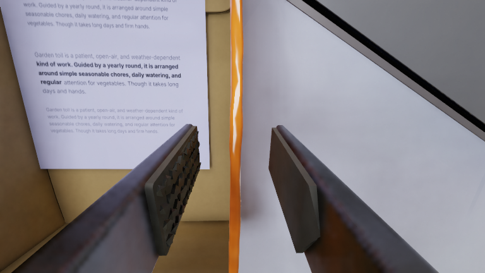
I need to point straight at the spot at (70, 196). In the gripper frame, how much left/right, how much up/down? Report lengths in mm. Left: 223 millimeters, down: 118 millimeters.
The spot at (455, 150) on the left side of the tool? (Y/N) N.
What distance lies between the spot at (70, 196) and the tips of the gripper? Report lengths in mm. 276 millimeters.
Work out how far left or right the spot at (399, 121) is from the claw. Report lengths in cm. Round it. Right: 22 centimeters.
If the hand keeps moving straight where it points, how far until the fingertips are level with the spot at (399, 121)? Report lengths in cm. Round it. 13 centimeters.
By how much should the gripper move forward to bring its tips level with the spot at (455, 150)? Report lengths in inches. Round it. 5 inches.
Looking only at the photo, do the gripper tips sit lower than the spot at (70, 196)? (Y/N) N.
